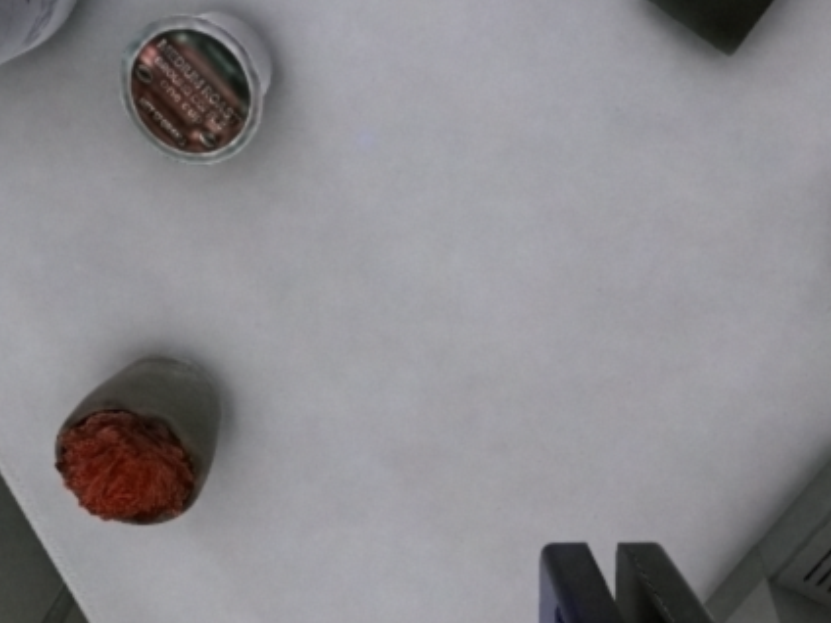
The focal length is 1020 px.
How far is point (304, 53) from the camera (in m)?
0.38
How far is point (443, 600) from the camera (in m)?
0.51
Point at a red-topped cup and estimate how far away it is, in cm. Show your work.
Location: (144, 455)
Edge pixels: (83, 507), (213, 377)
Apparent span = √((213 - 83)² + (507 - 377)²) = 184 px
Actual span ≈ 7.8 cm
Depth = focal length × actual span / apparent span = 1020 × 7.8 / 184 = 43.2 cm
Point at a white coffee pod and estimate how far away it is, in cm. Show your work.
Location: (200, 104)
Edge pixels: (195, 15), (195, 164)
Apparent span = 164 - 15 = 149 px
Actual span ≈ 4.9 cm
Depth = focal length × actual span / apparent span = 1020 × 4.9 / 149 = 33.5 cm
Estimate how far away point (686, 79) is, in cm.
37.5
